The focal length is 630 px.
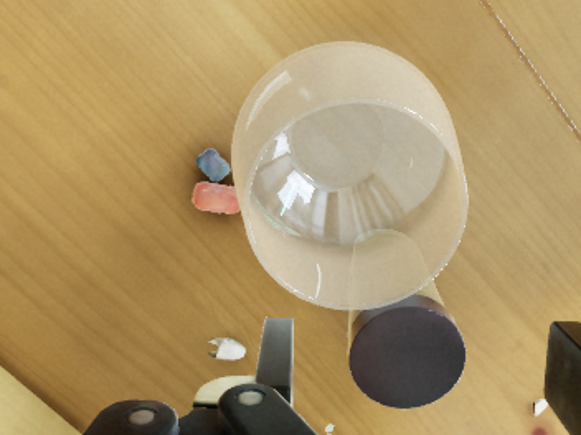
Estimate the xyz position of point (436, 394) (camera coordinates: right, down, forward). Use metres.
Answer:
(0.056, 0.068, 0.239)

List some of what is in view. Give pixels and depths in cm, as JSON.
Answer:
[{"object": "small white fragment", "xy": [230, 353], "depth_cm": 33.1}, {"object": "blue jelly sweet", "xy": [208, 157], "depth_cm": 29.4}, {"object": "red jelly sweet", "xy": [218, 198], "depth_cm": 29.2}, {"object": "clear stemless glass", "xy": [368, 211], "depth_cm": 28.8}]

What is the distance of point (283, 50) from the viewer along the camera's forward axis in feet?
0.932

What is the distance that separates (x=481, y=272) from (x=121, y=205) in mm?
183

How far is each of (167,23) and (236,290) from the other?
0.438 ft

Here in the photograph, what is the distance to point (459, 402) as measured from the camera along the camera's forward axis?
1.128 ft

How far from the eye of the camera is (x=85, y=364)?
0.340 meters

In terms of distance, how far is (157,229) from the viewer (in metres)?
0.314

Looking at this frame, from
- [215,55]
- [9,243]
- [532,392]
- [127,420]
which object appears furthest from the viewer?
[532,392]

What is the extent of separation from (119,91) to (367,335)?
0.159 m

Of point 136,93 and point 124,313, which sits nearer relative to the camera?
point 136,93

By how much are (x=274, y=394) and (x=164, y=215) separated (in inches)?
8.22

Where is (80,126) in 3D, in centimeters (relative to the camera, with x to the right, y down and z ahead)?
(-9.8, -4.3, 29.8)

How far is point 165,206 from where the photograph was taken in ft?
1.017

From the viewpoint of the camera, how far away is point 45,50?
0.287 m

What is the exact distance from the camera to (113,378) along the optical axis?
343 mm

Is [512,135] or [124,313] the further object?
[124,313]

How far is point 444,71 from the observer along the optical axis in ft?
0.937
